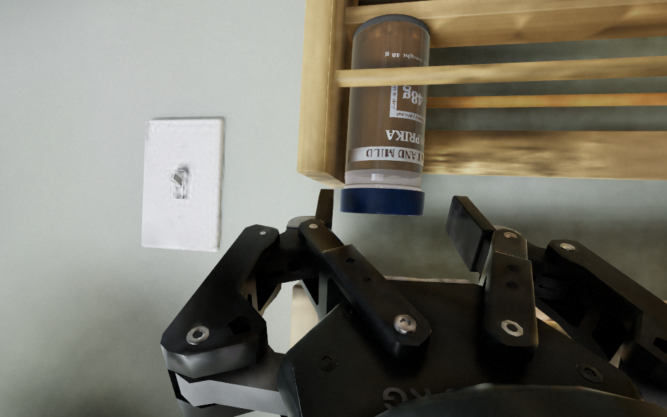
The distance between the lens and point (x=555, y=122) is 22.0 cm.
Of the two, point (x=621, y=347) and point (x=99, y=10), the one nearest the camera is point (x=621, y=347).
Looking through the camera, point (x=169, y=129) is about 26.7 cm away.
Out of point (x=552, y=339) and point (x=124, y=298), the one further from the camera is point (x=124, y=298).
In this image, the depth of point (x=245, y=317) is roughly 8.0 cm.
